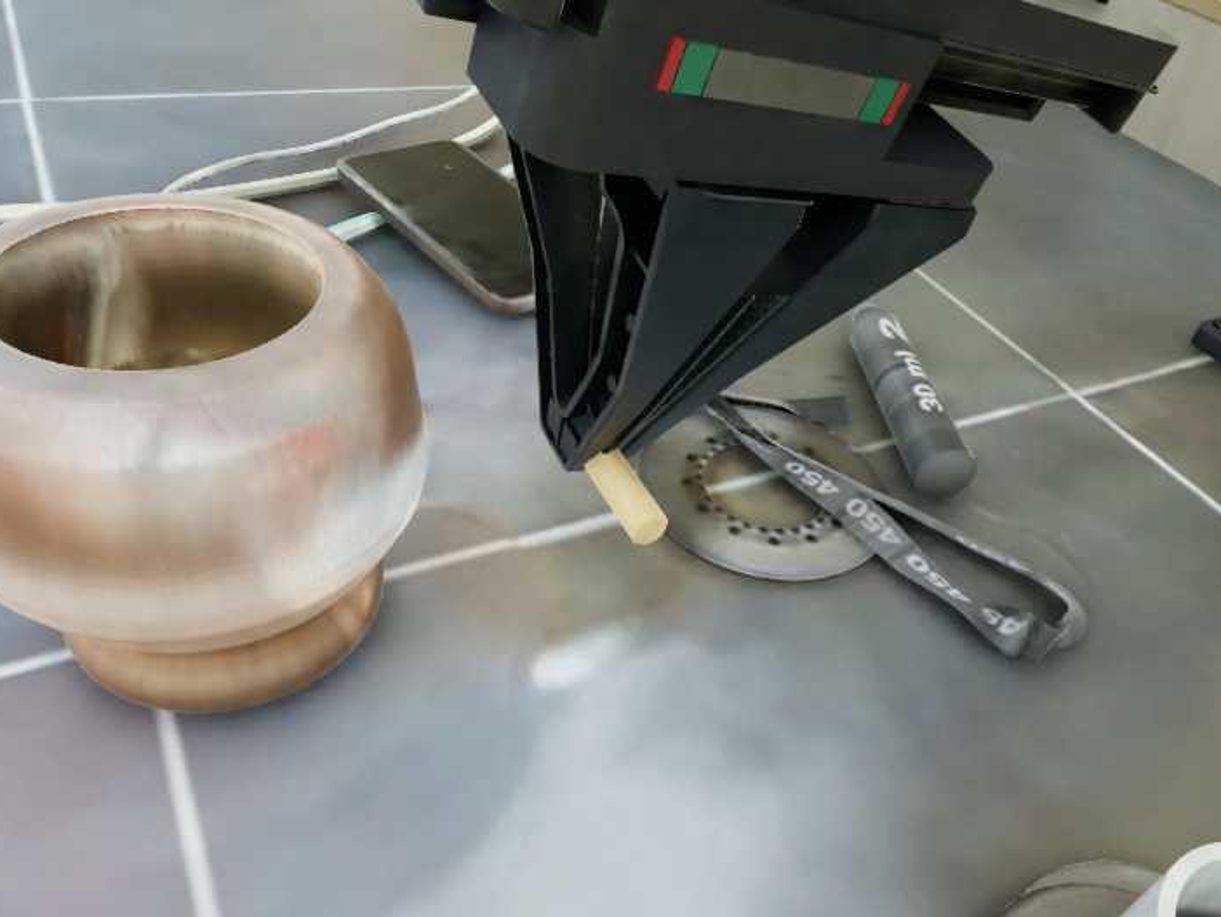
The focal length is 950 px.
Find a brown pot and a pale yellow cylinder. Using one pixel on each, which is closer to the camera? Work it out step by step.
Brown pot: at (202, 538), depth ≈ 20.4 cm
Pale yellow cylinder: at (628, 488), depth ≈ 16.9 cm
Comparison: 16.9 < 20.4
Answer: pale yellow cylinder
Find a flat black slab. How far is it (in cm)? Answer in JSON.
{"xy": [409, 197], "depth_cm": 46.9}
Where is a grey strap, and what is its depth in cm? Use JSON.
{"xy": [896, 547], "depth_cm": 35.1}
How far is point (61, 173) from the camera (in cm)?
46.3
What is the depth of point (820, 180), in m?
0.114
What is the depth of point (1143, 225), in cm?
63.9
